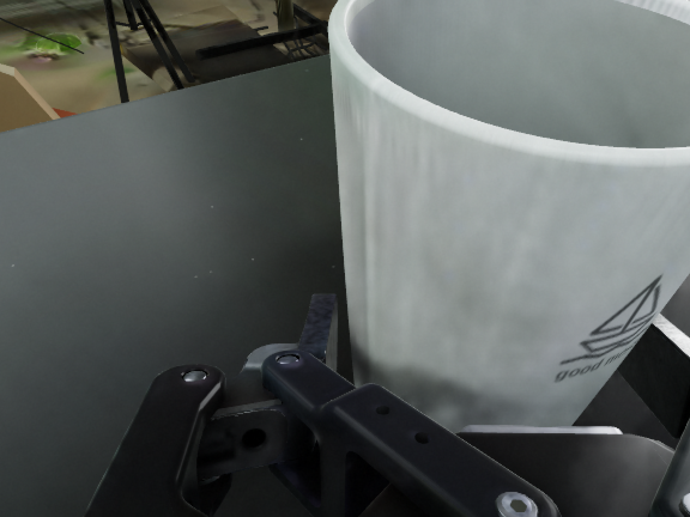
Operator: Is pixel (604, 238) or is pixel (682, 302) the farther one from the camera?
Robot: pixel (682, 302)
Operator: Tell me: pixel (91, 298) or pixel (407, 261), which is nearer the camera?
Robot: pixel (407, 261)
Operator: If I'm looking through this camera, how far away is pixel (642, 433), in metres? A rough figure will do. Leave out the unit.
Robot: 0.17
